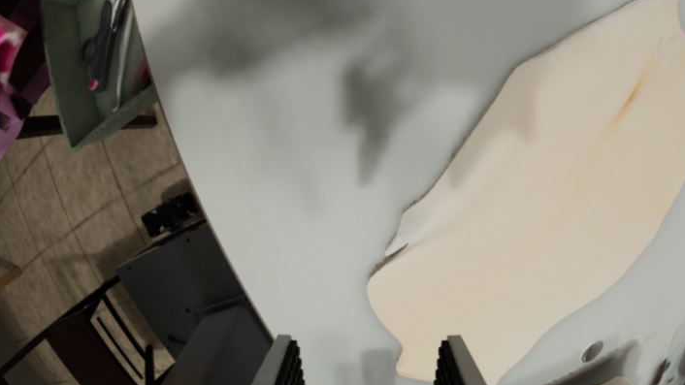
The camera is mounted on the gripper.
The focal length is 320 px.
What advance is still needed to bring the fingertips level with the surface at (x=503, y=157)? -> 0.11 m
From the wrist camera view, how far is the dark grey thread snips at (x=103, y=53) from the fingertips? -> 0.38 m
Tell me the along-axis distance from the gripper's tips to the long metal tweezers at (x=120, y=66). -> 0.18 m
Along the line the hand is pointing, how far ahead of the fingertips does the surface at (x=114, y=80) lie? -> 0.19 m
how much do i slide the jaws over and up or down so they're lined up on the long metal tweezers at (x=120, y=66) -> left: 0.25 m, then up: 0.17 m
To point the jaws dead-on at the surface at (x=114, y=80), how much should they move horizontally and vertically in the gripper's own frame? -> left: 0.27 m, then up: 0.16 m
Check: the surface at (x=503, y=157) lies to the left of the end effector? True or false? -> false
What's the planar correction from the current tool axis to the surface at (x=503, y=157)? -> right: 0.08 m, then up: 0.06 m
